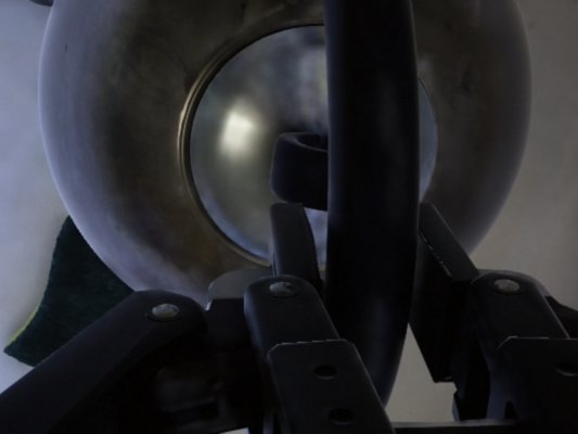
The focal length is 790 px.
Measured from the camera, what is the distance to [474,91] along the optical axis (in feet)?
0.810

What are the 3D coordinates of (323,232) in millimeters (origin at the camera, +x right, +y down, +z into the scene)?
(11, 5, 242)

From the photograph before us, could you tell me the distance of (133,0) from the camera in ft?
0.776

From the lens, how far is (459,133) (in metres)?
0.247

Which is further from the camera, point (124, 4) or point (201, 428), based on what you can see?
point (124, 4)

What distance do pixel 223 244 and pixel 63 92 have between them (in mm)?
72

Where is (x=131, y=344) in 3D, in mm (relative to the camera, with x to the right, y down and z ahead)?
(-22, 18, 110)

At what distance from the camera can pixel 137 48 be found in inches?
9.25

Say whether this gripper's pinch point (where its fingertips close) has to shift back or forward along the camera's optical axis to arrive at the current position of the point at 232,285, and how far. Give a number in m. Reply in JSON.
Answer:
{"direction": "back", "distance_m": 0.035}

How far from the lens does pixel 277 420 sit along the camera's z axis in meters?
0.102

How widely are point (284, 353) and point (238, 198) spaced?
13.7cm

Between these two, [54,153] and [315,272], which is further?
[54,153]

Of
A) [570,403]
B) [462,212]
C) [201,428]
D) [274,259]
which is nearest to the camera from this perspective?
[570,403]

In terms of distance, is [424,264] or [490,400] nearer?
[490,400]

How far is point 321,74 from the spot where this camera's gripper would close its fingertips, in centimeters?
7.0

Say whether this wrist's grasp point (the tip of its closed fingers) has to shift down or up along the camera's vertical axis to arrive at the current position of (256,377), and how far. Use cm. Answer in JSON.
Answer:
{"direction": "down", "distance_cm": 1.9}

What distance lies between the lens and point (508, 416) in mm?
106

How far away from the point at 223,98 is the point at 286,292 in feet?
0.376

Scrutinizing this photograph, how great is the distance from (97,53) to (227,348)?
14.9 cm

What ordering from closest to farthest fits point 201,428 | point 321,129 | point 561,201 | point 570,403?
point 570,403 < point 201,428 < point 321,129 < point 561,201

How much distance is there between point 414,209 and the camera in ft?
0.470

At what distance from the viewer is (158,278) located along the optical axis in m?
0.266

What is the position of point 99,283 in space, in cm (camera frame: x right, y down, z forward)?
(-10.1, 3.6, 42.0)

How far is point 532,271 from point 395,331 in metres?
0.329

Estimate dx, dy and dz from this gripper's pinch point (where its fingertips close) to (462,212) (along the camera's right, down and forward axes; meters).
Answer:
(0.043, -0.008, 0.088)

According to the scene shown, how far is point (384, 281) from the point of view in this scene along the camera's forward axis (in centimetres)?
14.4
